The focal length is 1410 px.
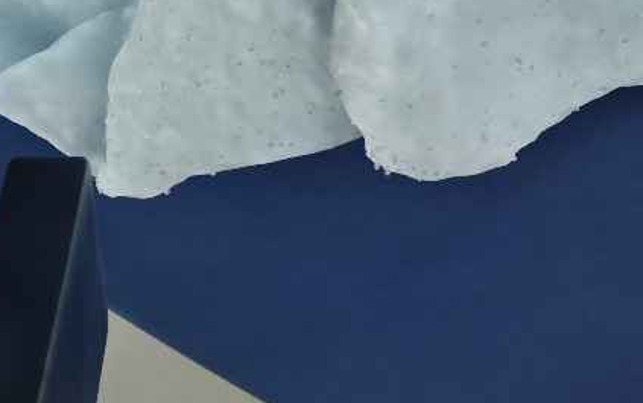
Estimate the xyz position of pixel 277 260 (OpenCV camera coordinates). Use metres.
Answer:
(-0.009, 0.013, 0.300)

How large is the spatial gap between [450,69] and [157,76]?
0.147 feet

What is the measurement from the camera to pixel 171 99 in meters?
0.214

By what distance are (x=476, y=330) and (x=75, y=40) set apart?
5.12 inches

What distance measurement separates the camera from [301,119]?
0.770ft

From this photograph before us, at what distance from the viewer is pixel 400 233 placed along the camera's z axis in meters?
0.296

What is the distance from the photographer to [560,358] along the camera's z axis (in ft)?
1.055

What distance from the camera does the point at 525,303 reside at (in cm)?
31.0

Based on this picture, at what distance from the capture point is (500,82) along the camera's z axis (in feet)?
0.750

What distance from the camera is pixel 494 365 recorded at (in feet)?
1.059

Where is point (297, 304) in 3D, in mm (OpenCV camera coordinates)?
(-5, 23, 309)

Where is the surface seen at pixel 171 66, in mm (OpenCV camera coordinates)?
(-22, -20, 209)

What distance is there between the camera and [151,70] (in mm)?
209

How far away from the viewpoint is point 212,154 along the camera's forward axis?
0.755 ft
